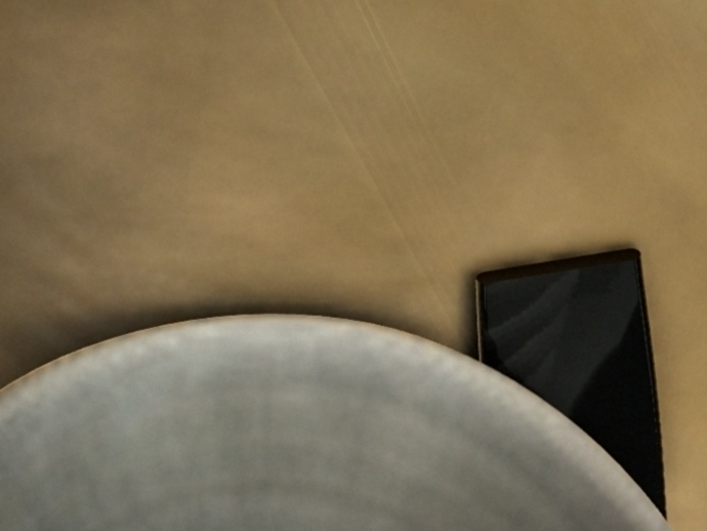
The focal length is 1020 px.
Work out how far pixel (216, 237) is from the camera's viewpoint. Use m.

Its depth is about 0.099 meters.

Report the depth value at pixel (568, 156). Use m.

Estimated at 0.093 meters.

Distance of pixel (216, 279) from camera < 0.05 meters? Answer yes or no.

no

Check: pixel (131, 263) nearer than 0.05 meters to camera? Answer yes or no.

no

